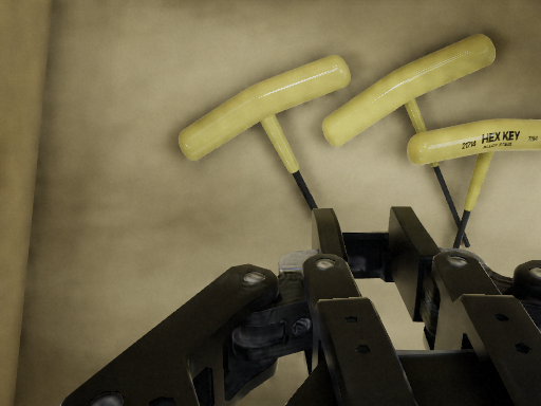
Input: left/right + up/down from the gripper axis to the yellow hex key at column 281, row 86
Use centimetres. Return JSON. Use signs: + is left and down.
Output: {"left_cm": 3, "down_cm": -4}
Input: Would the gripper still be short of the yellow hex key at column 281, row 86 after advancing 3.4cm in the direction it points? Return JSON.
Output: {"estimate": true}
